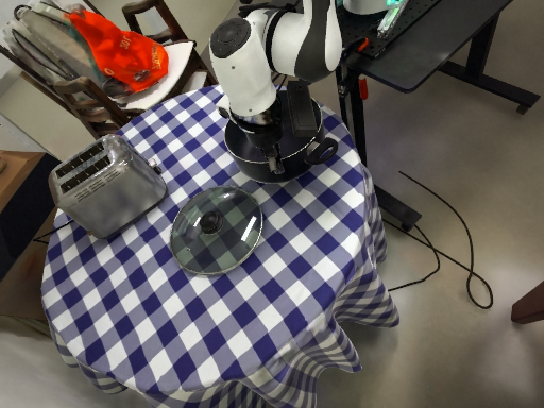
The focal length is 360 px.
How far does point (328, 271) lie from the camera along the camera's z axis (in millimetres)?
782

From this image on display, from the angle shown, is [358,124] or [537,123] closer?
[358,124]

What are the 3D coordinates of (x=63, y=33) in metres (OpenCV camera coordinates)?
(-0.883, -0.721, 1.528)

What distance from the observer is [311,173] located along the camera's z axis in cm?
92.2

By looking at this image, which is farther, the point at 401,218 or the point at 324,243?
the point at 401,218

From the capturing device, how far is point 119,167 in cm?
85.3

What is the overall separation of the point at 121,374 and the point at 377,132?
1571mm

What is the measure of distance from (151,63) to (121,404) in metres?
1.341

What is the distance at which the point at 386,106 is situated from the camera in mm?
1932

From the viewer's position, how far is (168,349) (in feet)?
2.579

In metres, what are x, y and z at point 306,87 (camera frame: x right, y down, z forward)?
(0.067, -0.225, 0.699)

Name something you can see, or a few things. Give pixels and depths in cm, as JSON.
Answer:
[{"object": "orange bag", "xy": [146, 57], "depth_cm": 162.3}, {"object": "glass pot lid", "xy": [234, 224], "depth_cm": 87.1}, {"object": "silver toaster", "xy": [94, 177], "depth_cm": 84.6}]

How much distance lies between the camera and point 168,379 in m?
0.753

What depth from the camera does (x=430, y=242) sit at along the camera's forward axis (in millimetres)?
1507

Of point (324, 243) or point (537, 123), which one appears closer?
point (324, 243)

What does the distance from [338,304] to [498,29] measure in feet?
6.368

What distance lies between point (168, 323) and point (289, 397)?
0.347 metres

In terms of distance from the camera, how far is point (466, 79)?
5.785 ft
